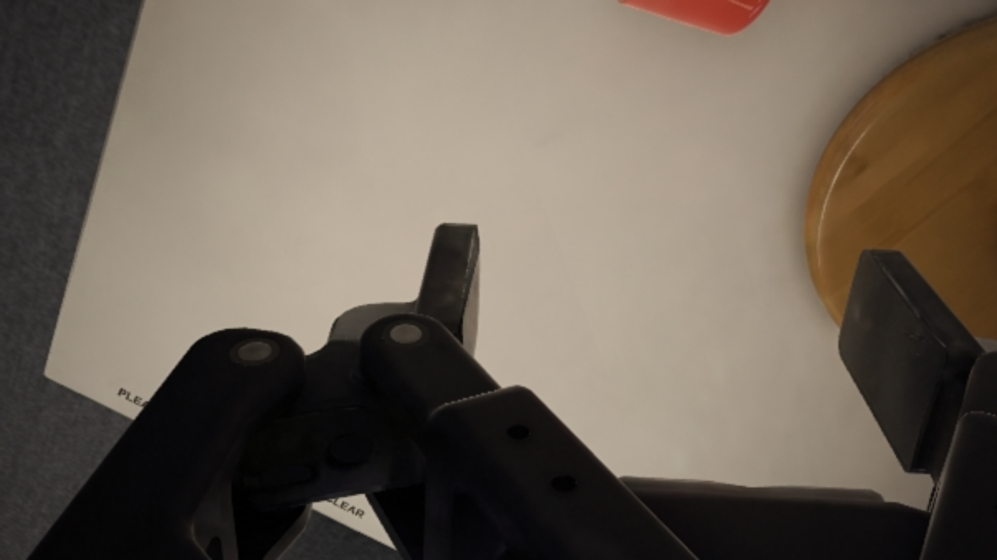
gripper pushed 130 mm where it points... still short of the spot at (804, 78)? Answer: Yes.
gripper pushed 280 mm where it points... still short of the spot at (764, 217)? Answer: No.
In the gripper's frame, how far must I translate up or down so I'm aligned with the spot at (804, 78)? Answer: 15 mm down.
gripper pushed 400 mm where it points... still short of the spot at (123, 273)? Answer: No.
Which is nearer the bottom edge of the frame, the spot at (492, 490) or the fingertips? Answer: The spot at (492, 490).
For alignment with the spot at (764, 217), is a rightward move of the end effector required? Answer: Yes.
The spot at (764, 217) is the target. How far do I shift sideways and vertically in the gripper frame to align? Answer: 75 mm right / 75 mm down.
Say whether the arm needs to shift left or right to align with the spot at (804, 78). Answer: right
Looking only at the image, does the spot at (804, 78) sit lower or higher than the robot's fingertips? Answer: Higher.
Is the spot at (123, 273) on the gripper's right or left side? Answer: left
